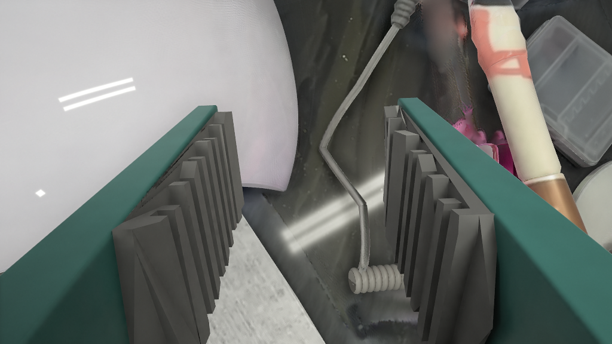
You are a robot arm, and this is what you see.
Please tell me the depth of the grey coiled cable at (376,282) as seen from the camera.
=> Approximately 0.149 metres.
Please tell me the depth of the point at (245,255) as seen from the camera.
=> Approximately 0.161 metres.
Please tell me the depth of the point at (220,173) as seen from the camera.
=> Approximately 0.063 metres.
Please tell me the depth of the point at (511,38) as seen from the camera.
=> Approximately 0.155 metres.
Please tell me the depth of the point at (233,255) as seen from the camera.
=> Approximately 0.161 metres.
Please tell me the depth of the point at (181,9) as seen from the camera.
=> Approximately 0.107 metres.
